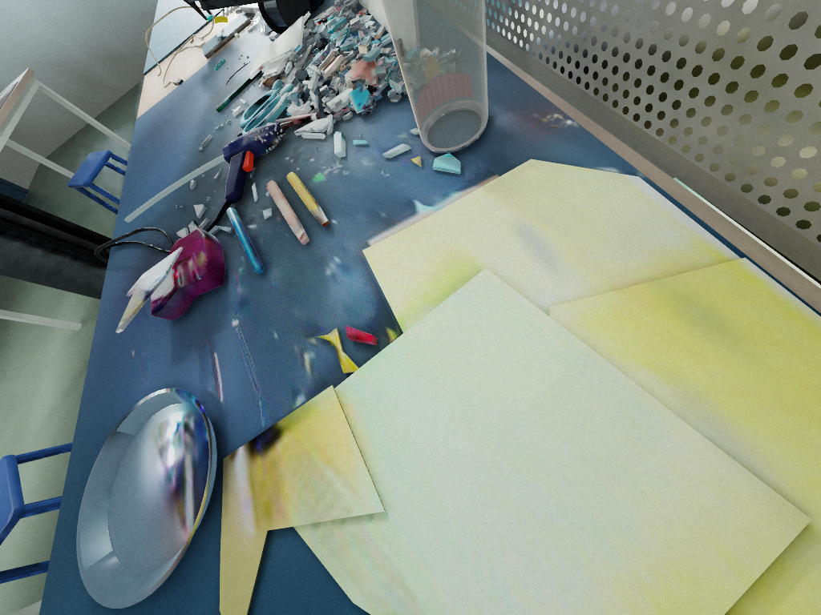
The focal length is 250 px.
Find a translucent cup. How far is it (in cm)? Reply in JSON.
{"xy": [434, 54], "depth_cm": 18.5}
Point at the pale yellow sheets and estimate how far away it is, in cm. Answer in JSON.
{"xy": [597, 236], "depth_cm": 18.6}
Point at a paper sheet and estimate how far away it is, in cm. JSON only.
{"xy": [567, 451], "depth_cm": 14.9}
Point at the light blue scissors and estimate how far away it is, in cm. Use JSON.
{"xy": [275, 106], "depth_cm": 40.0}
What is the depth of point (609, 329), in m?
0.163
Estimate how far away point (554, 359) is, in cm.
16.5
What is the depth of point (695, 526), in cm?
12.4
